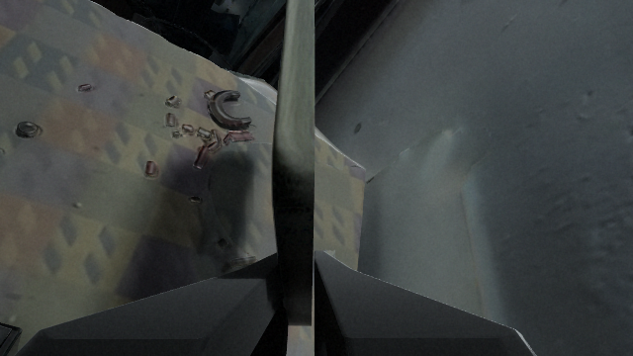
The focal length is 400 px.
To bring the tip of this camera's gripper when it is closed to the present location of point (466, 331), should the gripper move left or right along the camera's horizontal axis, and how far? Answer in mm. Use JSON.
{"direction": "right", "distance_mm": 19}

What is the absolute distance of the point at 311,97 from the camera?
78 mm

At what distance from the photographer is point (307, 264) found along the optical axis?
0.279ft

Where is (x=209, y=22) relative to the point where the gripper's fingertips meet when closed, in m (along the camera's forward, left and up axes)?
(0.565, 0.177, 0.290)

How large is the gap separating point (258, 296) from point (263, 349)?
0.04 meters

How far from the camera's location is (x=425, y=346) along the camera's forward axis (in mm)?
38

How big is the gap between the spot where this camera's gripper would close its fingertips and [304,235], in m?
0.04

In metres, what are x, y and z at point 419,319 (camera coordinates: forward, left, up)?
(0.045, -0.012, -0.016)

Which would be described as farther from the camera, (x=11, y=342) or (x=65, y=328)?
(x=11, y=342)

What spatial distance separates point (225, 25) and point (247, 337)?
28.40 inches

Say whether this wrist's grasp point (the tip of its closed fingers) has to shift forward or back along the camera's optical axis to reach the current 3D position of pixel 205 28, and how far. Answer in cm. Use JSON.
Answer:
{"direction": "forward", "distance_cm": 55.4}

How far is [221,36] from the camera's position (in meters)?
0.68

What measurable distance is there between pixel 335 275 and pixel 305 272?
0.02 metres

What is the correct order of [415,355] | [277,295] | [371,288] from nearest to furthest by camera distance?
[415,355], [371,288], [277,295]

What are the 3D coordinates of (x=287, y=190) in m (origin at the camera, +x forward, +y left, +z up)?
(0.069, 0.005, -0.002)

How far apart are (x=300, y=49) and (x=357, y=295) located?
0.06 m

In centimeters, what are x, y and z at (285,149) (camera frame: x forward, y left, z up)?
(6.9, 0.5, 0.5)

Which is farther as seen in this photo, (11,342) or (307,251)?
(11,342)

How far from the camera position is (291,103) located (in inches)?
3.01

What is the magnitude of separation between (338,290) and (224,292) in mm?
17

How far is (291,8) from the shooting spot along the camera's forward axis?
0.10 meters

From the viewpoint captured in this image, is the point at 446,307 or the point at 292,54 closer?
the point at 446,307

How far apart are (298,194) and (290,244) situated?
0.01 metres

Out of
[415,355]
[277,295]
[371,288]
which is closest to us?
[415,355]

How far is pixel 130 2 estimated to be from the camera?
0.65m

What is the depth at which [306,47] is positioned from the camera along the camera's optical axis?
0.09 m

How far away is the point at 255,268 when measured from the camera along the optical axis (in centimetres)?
8.1
